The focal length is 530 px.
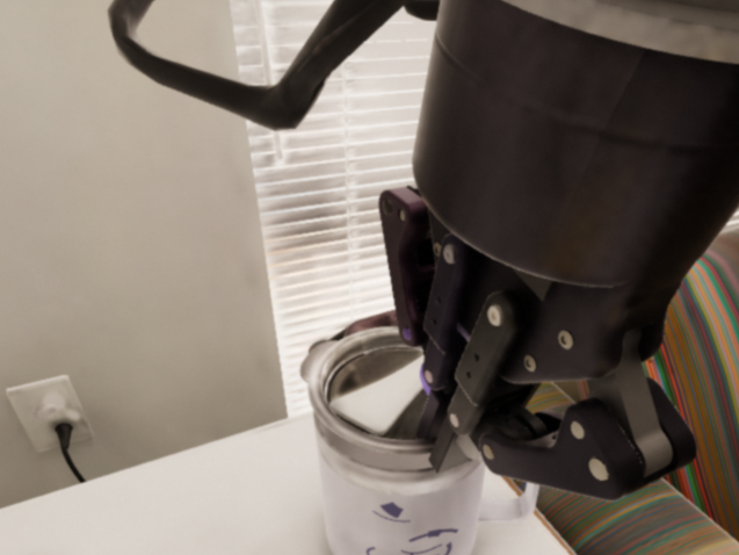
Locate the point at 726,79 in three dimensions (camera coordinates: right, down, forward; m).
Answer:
(0.052, -0.028, 0.082)

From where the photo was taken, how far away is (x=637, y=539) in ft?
1.14

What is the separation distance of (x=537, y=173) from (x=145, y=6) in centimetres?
9.1

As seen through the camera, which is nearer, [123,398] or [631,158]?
[631,158]

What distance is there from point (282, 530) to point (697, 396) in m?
0.35

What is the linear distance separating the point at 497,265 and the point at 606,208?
0.166ft

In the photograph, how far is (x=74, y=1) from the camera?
1.937 feet

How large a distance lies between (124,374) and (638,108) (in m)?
0.81

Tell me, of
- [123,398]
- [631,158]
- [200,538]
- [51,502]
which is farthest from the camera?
[123,398]

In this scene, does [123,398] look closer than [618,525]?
No

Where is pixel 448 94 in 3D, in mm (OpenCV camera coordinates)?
(15, -34, 108)

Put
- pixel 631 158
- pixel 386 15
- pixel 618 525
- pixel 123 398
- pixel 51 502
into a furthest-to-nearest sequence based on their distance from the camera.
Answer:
pixel 123 398 > pixel 618 525 > pixel 51 502 > pixel 631 158 > pixel 386 15

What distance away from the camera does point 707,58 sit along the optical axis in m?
0.08

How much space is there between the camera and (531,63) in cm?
9.0

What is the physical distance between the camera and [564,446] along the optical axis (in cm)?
13.1

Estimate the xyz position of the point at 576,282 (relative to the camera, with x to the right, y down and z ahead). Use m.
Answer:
(0.043, 0.002, 0.110)

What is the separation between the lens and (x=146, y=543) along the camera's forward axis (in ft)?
0.98

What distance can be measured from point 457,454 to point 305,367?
0.09m

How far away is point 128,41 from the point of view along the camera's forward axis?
107 mm

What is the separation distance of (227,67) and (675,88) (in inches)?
26.19

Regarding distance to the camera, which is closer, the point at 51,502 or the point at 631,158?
the point at 631,158

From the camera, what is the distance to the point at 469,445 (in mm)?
186

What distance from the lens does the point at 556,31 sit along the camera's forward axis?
8.6 centimetres
